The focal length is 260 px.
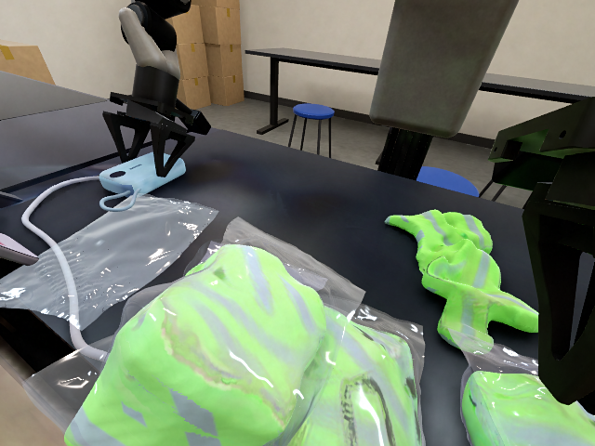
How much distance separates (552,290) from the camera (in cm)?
11.1

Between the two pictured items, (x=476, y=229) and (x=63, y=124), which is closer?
(x=476, y=229)

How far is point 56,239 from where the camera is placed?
29.9 cm

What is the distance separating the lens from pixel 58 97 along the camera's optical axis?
0.746m

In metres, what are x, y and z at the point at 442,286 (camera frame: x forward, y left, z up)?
(0.251, -0.142, -0.062)

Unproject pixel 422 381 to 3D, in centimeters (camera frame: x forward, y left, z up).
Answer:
(20.4, -10.0, -12.6)

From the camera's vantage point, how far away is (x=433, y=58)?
1.366 feet

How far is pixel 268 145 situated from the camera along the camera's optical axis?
1.867ft

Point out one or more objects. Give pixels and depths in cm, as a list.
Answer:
- light blue case [139,173]: 37.8 cm
- empty clear bag [58,275]: 24.4 cm
- filled bag [245,289]: 14.8 cm
- phone [18,255]: 24.3 cm
- crumpled green striped cloth [446,255]: 29.3 cm
- white cable [37,200]: 34.3 cm

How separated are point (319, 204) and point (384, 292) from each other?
170 mm

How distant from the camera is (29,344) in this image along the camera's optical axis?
32.0 centimetres

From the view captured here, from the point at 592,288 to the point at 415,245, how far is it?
22.1cm

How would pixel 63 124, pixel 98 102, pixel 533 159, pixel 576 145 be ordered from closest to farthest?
pixel 576 145, pixel 533 159, pixel 63 124, pixel 98 102

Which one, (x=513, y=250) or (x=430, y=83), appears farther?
(x=430, y=83)

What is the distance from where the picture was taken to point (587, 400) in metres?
0.101

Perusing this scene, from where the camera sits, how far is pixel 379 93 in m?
0.479

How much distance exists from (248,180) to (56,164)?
32.8 centimetres

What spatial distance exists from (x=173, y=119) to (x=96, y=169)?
16.3cm
